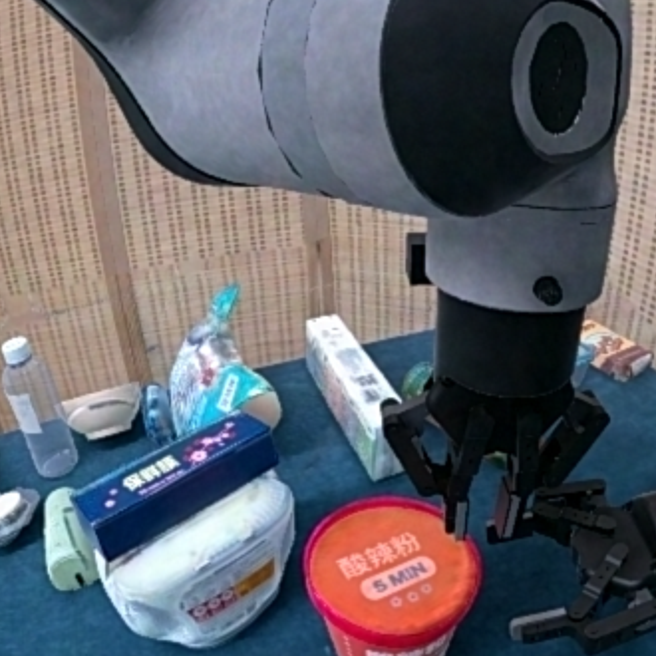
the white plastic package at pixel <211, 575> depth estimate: 38.7 cm
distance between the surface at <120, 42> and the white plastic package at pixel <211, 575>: 34.9 cm
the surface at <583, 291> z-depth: 22.9 cm
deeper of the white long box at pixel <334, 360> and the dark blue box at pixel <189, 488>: The white long box
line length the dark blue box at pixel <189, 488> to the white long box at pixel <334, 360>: 32.8 cm
